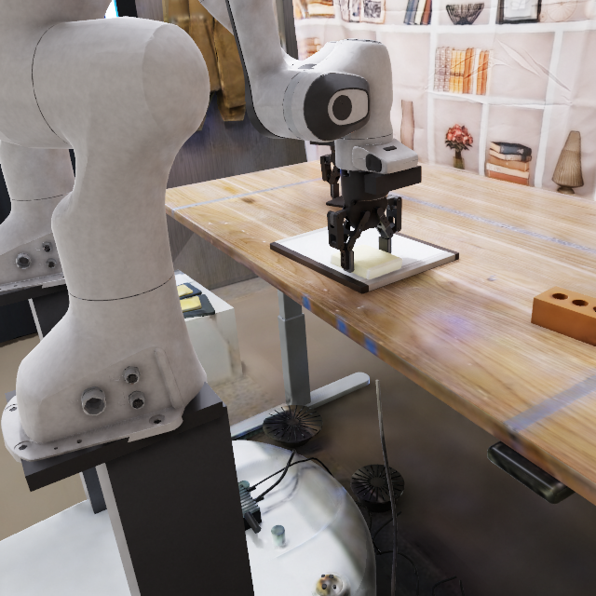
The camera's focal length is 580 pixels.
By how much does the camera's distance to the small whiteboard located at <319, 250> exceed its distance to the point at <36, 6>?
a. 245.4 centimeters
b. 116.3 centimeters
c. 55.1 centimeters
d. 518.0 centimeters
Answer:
c
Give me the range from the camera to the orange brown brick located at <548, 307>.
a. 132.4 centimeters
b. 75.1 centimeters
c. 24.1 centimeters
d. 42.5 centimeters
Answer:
b
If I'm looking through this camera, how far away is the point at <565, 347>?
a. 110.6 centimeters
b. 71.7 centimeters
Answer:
b
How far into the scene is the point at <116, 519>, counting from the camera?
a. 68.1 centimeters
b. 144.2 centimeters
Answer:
a
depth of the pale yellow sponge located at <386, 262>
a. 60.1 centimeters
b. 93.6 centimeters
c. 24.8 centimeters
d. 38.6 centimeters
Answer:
b
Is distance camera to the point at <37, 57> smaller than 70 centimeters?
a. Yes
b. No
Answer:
a
